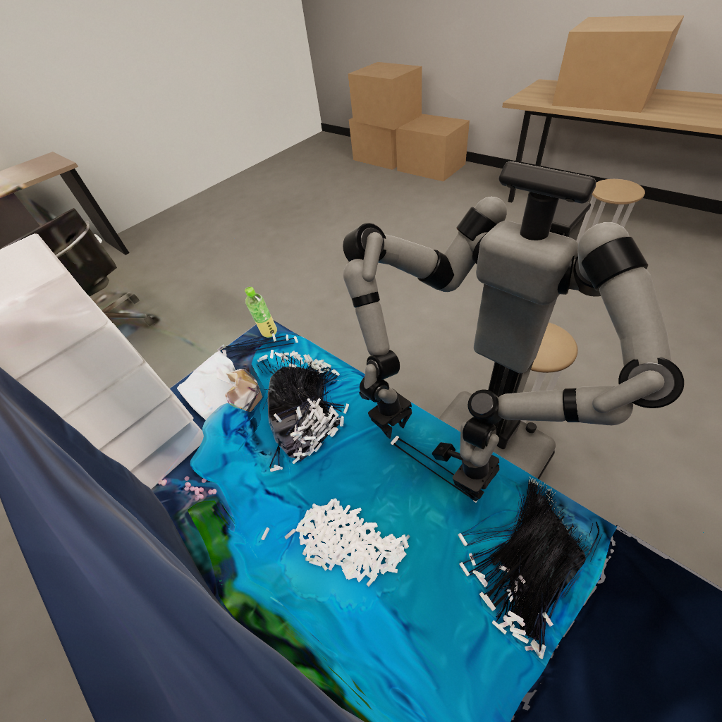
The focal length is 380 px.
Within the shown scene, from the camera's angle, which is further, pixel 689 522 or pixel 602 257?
pixel 689 522

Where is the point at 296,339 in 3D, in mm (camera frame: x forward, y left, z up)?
(1401, 236, 79)

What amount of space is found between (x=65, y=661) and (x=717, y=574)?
248.5 centimetres

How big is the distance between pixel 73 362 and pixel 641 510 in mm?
2034

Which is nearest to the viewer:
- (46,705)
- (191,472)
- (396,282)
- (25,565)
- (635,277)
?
(635,277)

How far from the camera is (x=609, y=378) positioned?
2.038m

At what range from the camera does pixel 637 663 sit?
28.83 inches

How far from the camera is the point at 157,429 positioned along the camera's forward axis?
99.6 cm

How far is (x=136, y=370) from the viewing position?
2.864 feet

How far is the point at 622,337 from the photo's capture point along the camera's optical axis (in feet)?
2.223

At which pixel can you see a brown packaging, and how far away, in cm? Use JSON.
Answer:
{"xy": [241, 375], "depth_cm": 125.5}

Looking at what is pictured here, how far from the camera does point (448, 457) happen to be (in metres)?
0.911

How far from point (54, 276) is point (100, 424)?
352 mm

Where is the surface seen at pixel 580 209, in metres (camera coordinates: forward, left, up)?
(0.894, -0.513, 0.353)

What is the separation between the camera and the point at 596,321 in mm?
2313

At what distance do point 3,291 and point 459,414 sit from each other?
1.572m

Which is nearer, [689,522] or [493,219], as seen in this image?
[493,219]

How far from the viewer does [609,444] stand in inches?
70.92
